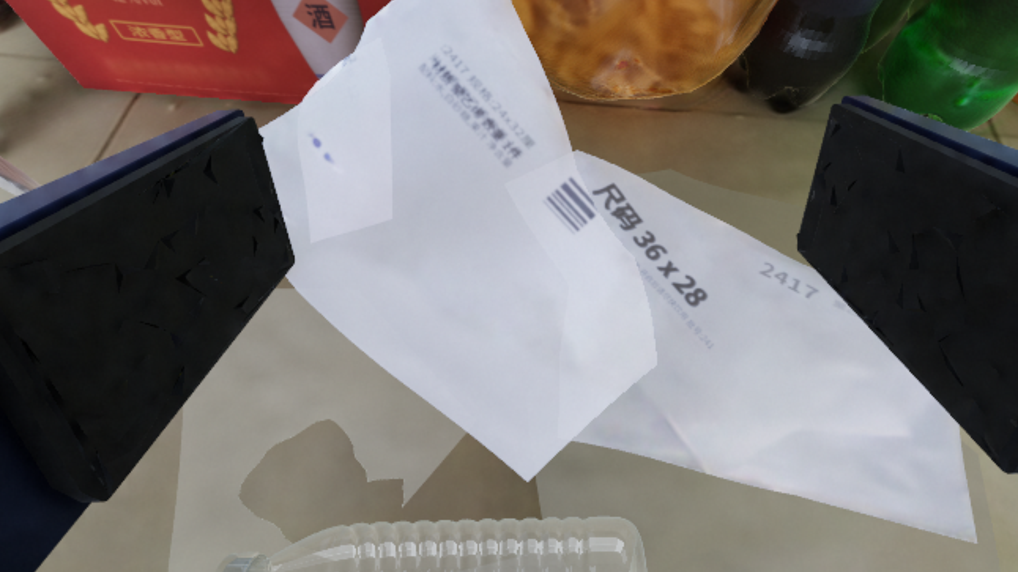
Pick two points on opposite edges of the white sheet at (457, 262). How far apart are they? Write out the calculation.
Real size ≈ 30.2 cm
Endpoints: (356, 49), (551, 458)
Size in the image = √((551 - 356)² + (458 - 49)²) = 453 px
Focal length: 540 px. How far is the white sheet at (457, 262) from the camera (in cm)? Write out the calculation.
Depth = focal length · real size / size in the image = 540 · 30.2 / 453 = 36.0 cm
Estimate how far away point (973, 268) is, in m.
0.057
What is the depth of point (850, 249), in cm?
7.8
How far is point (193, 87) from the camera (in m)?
0.491
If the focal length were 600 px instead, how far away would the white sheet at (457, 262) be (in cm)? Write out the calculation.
Depth = focal length · real size / size in the image = 600 · 30.2 / 453 = 40.0 cm
